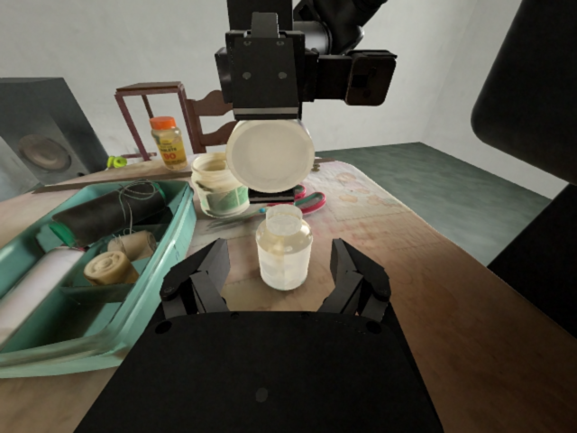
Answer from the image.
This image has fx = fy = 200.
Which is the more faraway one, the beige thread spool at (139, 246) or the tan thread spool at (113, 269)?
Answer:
the beige thread spool
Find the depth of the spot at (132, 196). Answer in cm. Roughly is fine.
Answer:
around 26 centimetres
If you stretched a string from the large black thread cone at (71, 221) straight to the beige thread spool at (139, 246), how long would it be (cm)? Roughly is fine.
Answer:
around 7 centimetres
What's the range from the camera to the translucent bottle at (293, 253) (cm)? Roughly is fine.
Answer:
around 19 centimetres
